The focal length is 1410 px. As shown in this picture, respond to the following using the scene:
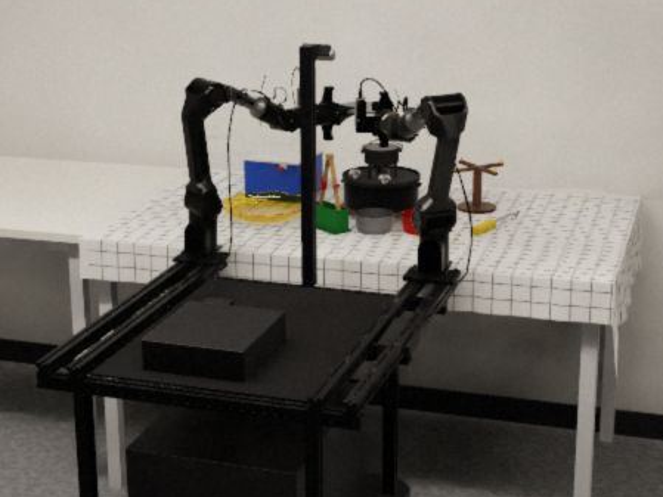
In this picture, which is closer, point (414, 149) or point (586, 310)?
point (586, 310)

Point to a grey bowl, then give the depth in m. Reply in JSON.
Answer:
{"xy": [377, 223], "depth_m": 3.755}

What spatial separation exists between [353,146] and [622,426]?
1.186m

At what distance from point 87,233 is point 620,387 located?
168.4 centimetres

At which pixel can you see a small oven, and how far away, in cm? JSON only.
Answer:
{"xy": [386, 158], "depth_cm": 391.2}

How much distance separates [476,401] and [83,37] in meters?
1.708

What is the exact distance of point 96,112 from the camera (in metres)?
4.564

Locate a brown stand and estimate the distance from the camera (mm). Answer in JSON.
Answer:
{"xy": [489, 207], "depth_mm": 4004}

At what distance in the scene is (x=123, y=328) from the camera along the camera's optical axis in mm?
3126

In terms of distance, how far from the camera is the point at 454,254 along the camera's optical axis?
3600 millimetres

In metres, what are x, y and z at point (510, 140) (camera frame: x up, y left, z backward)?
(0.319, -0.529, -4.190)

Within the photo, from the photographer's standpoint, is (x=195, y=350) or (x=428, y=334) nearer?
(x=195, y=350)

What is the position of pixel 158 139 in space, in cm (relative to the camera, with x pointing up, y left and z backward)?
(35.2, 55.7, -452.5)

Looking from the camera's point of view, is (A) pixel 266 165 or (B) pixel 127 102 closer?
(A) pixel 266 165

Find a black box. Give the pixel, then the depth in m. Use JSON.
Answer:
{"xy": [228, 347], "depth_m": 2.880}

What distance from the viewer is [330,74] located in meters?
4.294

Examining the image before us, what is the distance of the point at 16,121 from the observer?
4.660 metres

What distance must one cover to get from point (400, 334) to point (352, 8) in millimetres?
1454

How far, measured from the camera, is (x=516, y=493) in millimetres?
3970

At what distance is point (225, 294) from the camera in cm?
341.6

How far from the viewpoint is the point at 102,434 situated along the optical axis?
4.345 m
